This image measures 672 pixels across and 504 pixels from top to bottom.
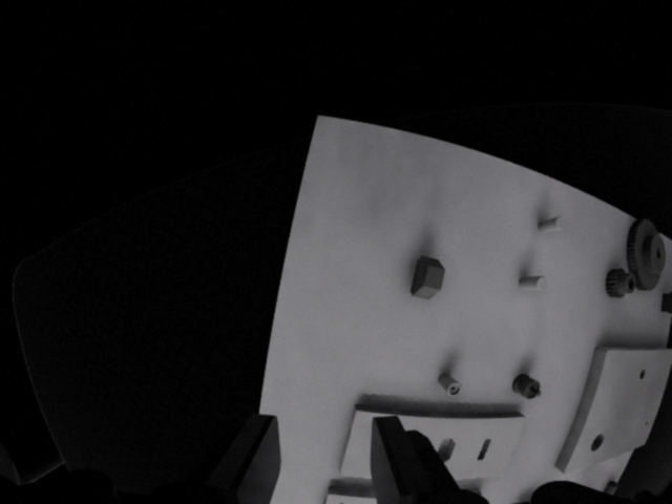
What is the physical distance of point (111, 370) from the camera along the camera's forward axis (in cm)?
15.4

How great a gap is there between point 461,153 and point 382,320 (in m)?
0.11

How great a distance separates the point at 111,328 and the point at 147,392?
0.168ft

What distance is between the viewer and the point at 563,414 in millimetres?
144

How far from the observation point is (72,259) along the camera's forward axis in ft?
0.53

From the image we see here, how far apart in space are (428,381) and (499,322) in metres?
0.06

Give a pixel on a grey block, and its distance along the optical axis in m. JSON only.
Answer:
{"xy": [429, 279], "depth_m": 0.127}

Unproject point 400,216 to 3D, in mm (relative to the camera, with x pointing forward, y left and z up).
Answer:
(156, -35, 19)

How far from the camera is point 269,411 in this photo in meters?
0.15

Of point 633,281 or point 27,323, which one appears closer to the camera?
point 633,281

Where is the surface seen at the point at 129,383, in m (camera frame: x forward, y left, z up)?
(0.153, 0.145, -0.093)

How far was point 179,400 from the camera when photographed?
6.02 inches

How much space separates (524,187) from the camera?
0.517ft

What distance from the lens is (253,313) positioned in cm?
15.8

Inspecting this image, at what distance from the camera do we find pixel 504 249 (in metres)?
0.15

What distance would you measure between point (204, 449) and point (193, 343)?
7.8 cm
